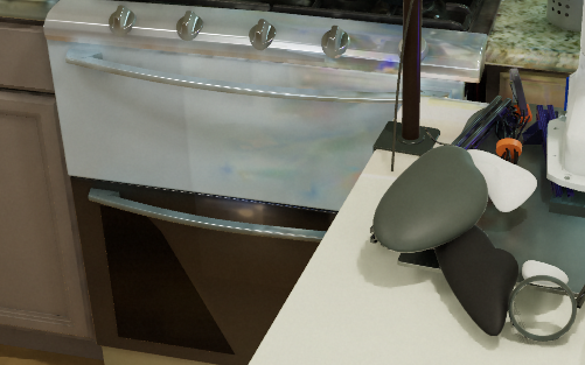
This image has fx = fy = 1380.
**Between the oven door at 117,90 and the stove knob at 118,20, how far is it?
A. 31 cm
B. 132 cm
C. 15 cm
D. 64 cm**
C. 15 cm

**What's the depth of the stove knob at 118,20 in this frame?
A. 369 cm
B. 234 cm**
B. 234 cm

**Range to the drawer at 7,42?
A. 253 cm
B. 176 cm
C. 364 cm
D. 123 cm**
A. 253 cm

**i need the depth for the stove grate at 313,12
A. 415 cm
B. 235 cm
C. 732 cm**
B. 235 cm

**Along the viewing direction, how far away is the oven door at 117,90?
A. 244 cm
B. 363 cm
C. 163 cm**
A. 244 cm

